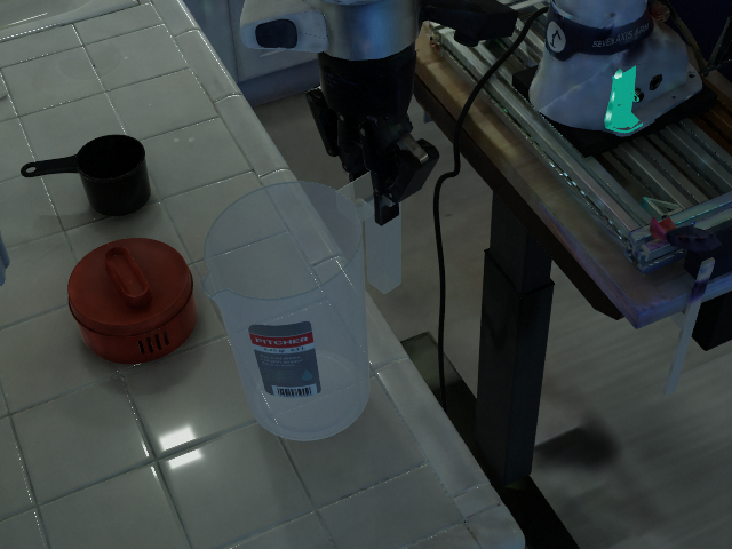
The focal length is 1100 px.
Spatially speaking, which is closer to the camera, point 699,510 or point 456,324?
point 699,510

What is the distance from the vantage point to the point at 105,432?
1034 mm

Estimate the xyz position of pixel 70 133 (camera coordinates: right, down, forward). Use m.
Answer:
(-0.359, -0.171, 1.337)

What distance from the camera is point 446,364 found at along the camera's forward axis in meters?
2.12

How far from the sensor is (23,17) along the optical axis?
1847 millimetres

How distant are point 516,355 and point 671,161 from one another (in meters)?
0.41

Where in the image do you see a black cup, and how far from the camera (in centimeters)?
(104, 181), 118.6 centimeters

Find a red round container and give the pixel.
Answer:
[110, 310]

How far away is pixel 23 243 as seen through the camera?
1211 mm

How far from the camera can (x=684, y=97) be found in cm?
139.0

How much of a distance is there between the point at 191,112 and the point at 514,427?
0.79m

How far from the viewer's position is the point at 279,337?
2.846 feet

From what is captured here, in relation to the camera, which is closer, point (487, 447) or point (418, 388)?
point (418, 388)

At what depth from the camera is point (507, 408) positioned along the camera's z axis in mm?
1779

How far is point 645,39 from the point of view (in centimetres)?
131.7

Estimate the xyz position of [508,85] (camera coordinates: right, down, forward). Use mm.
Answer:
(190, -252, 1468)

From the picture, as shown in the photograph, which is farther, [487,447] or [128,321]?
[487,447]

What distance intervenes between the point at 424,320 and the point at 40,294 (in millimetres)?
1255

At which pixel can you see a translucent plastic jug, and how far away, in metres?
(277, 230), 0.956 metres

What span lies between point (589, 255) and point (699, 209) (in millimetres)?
137
